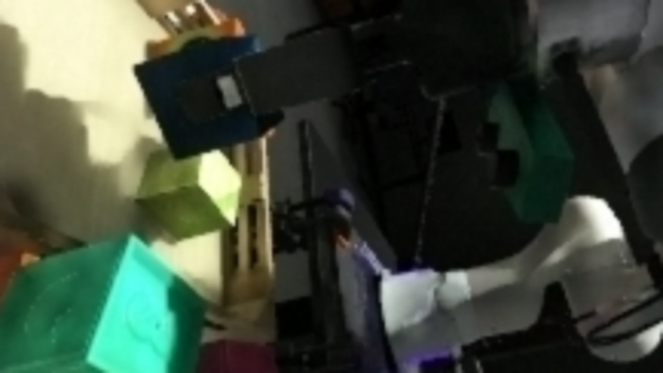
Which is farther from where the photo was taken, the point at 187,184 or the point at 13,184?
the point at 187,184

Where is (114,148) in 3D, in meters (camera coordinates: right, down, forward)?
(-0.153, -0.024, 0.358)

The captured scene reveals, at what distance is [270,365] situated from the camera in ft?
0.880

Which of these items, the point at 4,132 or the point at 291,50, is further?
the point at 4,132

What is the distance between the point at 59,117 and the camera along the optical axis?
317 millimetres

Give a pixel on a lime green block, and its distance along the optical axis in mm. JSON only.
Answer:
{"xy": [187, 188], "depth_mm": 351}

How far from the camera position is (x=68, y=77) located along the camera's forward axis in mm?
337

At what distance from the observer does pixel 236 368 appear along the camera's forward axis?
0.781 feet

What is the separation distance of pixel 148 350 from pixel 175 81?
0.473ft

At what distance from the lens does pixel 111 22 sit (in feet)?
1.321

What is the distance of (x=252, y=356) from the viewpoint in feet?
0.840

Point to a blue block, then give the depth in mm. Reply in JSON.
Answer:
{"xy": [209, 53], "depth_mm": 256}

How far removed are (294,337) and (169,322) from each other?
0.533 metres

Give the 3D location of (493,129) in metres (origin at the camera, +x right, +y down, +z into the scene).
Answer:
(0.103, -0.033, 0.293)

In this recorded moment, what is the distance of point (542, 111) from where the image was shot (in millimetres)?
228

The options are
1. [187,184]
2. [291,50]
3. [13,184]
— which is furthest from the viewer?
[187,184]

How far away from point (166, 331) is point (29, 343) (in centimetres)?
4.5

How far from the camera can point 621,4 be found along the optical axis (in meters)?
0.200

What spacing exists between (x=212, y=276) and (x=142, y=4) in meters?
0.250
